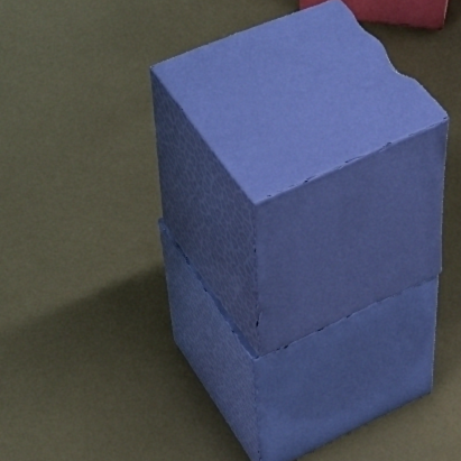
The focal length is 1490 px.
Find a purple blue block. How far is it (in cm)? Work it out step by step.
Position in the image: (377, 379)
Edge pixels: (173, 338), (431, 391)
Apparent size = sqrt((431 - 173)^2 + (391 - 338)^2) = 263 px
Actual size: about 8.4 cm
Depth = focal length * actual size / apparent size = 1490 * 8.4 / 263 = 47.6 cm
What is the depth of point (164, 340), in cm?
48.4
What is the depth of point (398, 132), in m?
0.38
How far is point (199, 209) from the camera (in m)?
0.40
